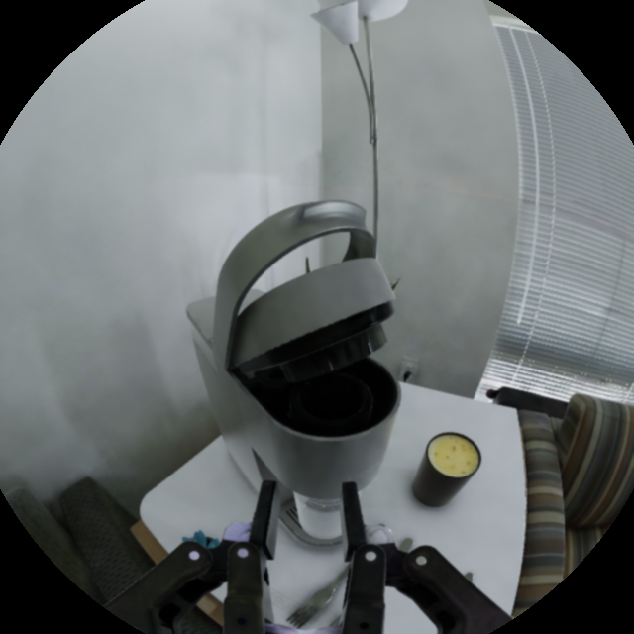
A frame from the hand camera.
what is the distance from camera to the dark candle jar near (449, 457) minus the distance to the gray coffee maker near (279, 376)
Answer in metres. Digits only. 0.067
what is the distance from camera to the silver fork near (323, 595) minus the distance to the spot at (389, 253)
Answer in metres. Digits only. -0.723
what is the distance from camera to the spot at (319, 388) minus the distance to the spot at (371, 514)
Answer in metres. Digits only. -0.085
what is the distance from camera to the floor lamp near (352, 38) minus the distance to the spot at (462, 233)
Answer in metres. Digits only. -0.415
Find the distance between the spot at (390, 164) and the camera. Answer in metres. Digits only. 0.757
